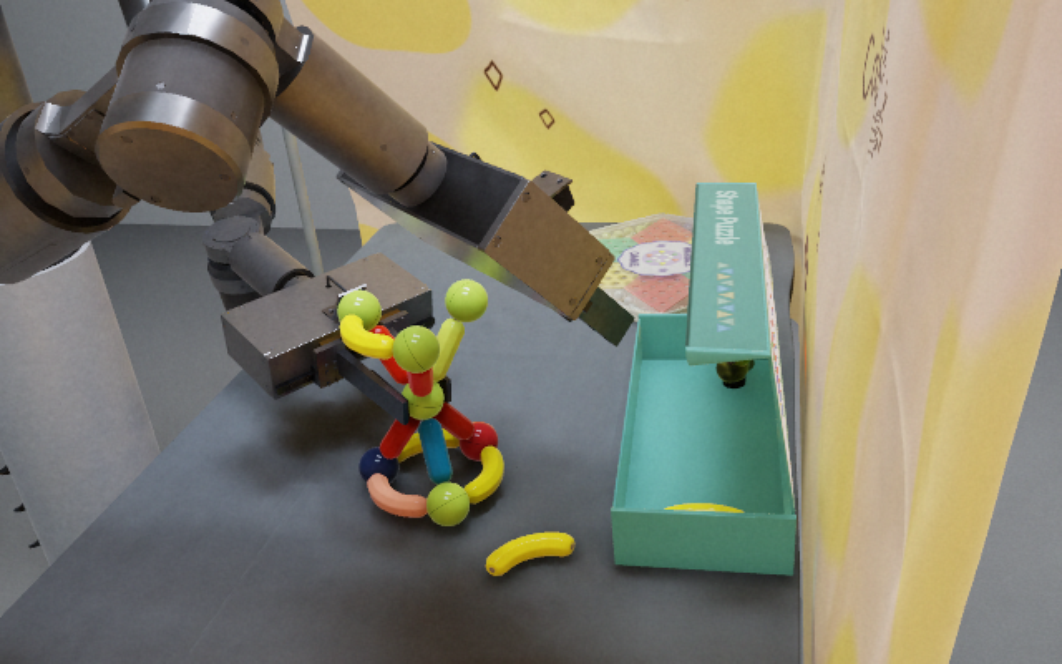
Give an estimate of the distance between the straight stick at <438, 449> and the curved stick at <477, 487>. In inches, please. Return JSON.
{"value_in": 2}
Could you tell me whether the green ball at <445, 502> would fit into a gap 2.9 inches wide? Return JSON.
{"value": true}
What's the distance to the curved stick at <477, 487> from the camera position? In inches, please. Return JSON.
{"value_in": 30}
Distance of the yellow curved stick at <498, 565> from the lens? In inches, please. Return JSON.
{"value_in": 28}
